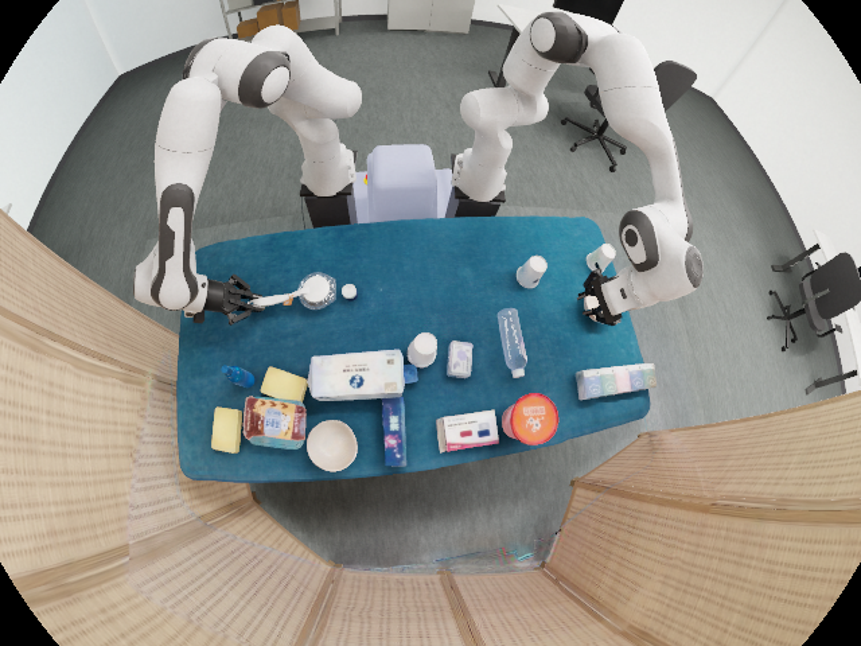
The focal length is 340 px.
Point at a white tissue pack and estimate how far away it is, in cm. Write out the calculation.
Location: (353, 369)
Edge pixels: (361, 352), (363, 399)
Apparent size = √((363 − 361)² + (399 − 352)²) = 47 px
Real size ≈ 10.9 cm
Distance from the camera = focal length × real size / apparent size = 340 × 10.9 / 47 = 78.9 cm
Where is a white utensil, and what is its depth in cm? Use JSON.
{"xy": [314, 298], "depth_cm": 80.8}
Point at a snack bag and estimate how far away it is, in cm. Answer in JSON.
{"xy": [287, 415], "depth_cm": 69.4}
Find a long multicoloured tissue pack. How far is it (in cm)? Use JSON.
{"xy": [600, 382], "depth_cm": 84.4}
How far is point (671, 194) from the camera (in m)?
0.499
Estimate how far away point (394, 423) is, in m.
0.759
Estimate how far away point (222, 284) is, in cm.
69.5
